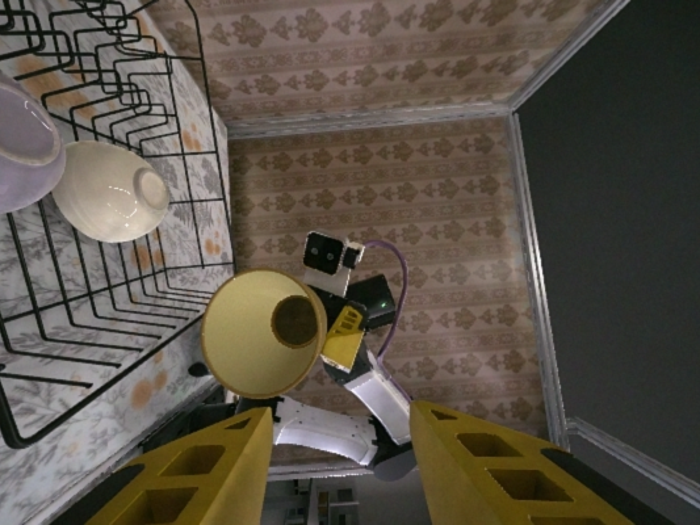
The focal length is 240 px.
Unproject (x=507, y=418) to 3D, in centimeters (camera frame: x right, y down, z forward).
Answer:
(46.6, 47.1, 78.9)

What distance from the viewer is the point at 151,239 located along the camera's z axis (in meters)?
0.376

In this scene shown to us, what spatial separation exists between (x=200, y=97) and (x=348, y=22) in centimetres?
38.9

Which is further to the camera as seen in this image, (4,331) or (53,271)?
(53,271)

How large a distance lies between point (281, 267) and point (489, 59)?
31.79 inches

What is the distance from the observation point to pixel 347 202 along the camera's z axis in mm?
806

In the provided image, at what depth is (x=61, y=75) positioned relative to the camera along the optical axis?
25.2 centimetres

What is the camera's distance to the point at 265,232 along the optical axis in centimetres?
77.6

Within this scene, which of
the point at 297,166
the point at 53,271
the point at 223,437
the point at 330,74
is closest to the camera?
the point at 223,437

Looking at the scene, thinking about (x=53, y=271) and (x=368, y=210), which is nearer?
(x=53, y=271)

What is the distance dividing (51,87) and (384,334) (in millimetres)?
807

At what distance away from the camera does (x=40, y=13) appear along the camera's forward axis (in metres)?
0.235

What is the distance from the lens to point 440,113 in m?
0.812

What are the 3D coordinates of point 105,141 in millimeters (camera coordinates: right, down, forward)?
(-338, -167, 304)

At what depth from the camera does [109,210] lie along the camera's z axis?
234 mm

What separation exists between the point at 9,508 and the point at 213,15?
764 millimetres

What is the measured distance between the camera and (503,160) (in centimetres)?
85.9
